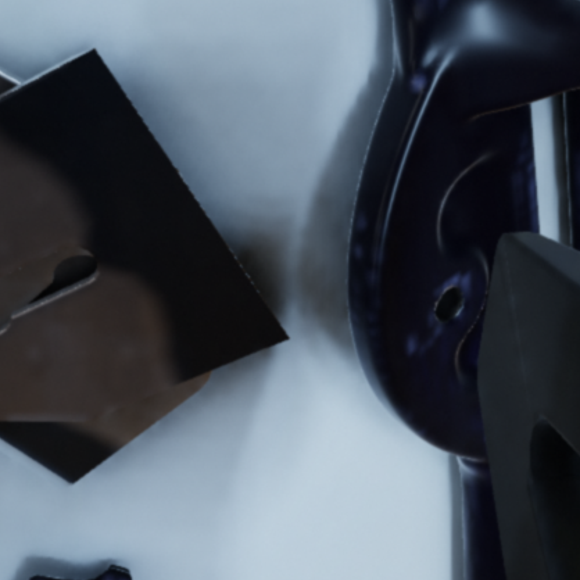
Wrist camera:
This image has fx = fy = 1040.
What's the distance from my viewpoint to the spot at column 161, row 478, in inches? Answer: Around 6.0 in.
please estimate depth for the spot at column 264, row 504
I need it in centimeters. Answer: Around 15.7 cm.
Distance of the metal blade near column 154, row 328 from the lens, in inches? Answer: Around 5.1 in.
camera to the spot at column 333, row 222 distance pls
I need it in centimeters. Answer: Around 12.7 cm.
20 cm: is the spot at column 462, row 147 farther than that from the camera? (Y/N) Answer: N.
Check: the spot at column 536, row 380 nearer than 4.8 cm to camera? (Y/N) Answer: N.
